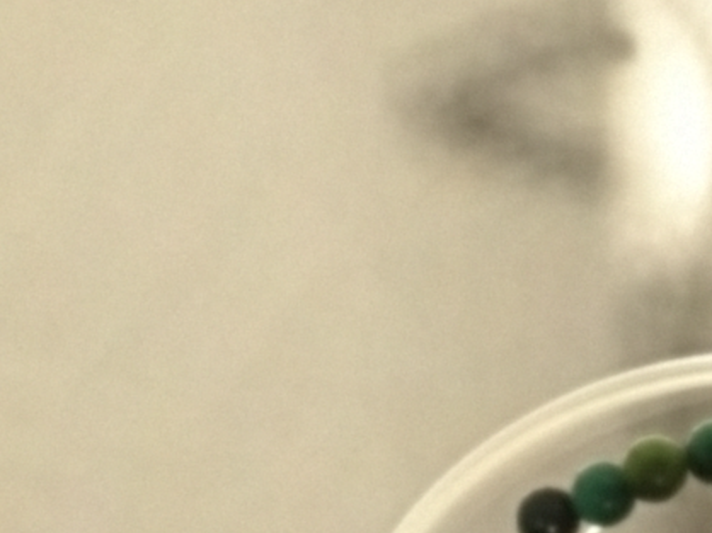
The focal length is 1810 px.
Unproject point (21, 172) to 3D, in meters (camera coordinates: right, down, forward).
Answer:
(-0.055, -0.016, 0.308)

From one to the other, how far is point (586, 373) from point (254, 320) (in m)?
0.06

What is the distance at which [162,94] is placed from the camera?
0.30 metres

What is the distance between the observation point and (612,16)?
0.929 ft

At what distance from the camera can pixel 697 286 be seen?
298mm

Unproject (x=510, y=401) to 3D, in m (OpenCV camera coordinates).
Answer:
(0.027, 0.023, 0.311)

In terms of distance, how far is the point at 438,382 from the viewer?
312 mm

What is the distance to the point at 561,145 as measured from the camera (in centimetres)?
29.2

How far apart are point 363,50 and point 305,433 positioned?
70 millimetres

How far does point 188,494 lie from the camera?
1.074ft

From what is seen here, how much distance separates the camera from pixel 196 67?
0.30 m

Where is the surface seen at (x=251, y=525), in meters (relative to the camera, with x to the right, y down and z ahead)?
(-0.019, 0.046, 0.328)

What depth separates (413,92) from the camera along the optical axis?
0.29 meters

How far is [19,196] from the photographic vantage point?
31.0 cm
